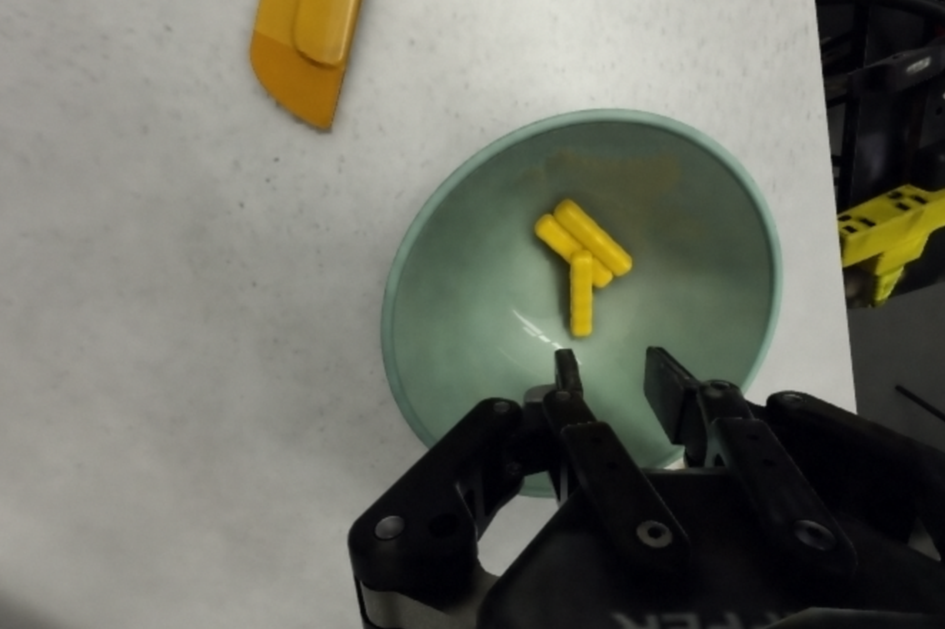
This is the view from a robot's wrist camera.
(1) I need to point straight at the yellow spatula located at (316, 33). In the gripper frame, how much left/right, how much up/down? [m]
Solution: Left: 0.12 m; up: 0.13 m.
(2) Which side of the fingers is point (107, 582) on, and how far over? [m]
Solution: Left: 0.31 m.
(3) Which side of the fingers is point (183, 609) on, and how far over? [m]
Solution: Left: 0.27 m.
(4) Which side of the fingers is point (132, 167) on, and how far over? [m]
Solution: Left: 0.21 m.
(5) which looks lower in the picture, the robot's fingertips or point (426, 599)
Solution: Point (426, 599).
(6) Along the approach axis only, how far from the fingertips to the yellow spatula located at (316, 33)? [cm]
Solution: 5 cm.
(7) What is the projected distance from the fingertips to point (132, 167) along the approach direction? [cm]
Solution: 5 cm.
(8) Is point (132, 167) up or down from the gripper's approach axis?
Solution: Up.
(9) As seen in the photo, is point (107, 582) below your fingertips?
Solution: Yes.
